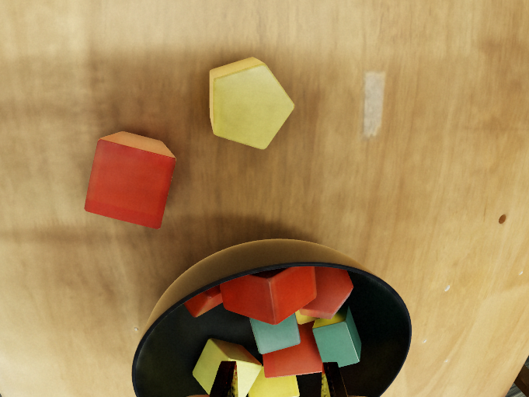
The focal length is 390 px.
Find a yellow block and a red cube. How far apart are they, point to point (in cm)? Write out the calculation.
Yellow block: pixel (238, 106), depth ≈ 17.6 cm
Red cube: pixel (127, 169), depth ≈ 18.3 cm
Difference across the image ≈ 6.3 cm
Depth difference = 18.3 - 17.6 = 0.7 cm
Total distance = √(difference across the image² + depth difference²) = √(6.3² + 0.7²) = 6.3 cm
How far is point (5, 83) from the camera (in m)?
0.180
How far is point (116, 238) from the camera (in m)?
0.226
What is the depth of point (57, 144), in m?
0.199
